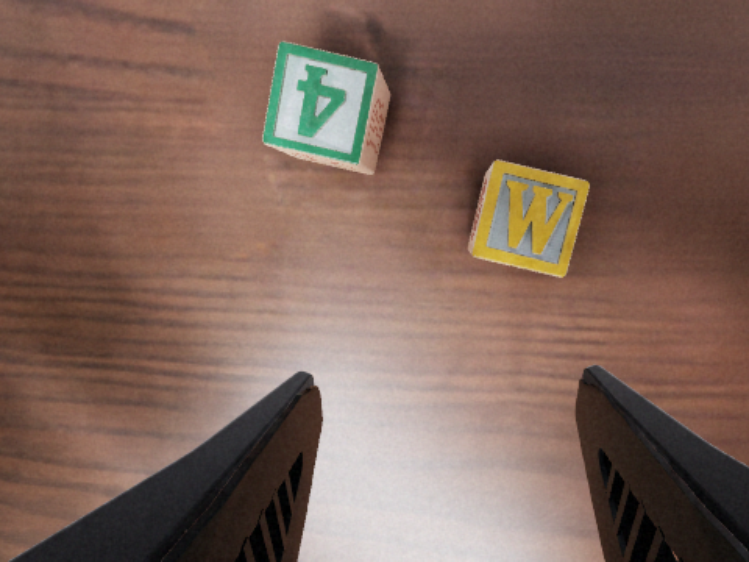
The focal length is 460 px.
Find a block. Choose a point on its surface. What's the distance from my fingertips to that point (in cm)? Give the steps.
Where the fingertips would meet: at (441, 397), depth ≈ 9.5 cm
Block: at (545, 214), depth ≈ 13.6 cm
Ahead = object depth − fingertip depth = 13.6 − 9.5 = 4.1 cm
Right of the fingertips ≈ 3.1 cm
Down from the fingertips ≈ -4.4 cm
Total distance = √(ahead² + right² + down²) = √(4.1² + 3.1² + (-4.4)²) = 6.8 cm
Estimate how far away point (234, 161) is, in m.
0.165
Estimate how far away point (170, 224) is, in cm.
16.8
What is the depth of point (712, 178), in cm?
16.4
